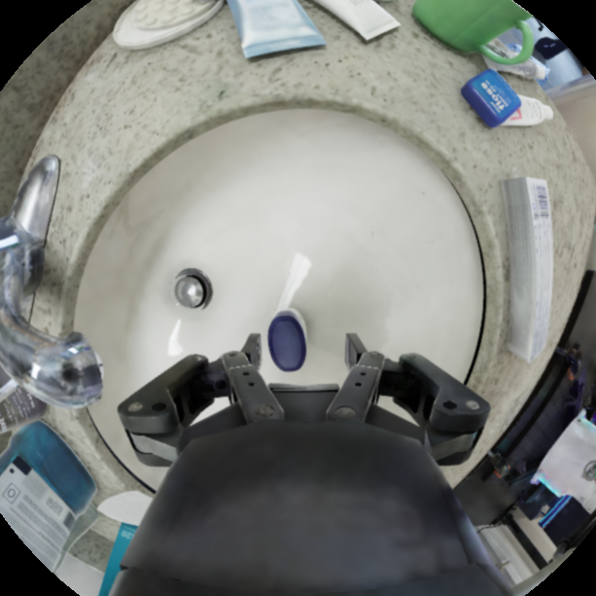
Under 10cm from the camera, the blue white container at (292, 338)? Answer yes or no. No
The white tube at (375, 26) or point (228, 203): which one is farther away from the camera? Point (228, 203)
How much distance separates the camera from the long box at (529, 262)? Use cm. 13.1cm
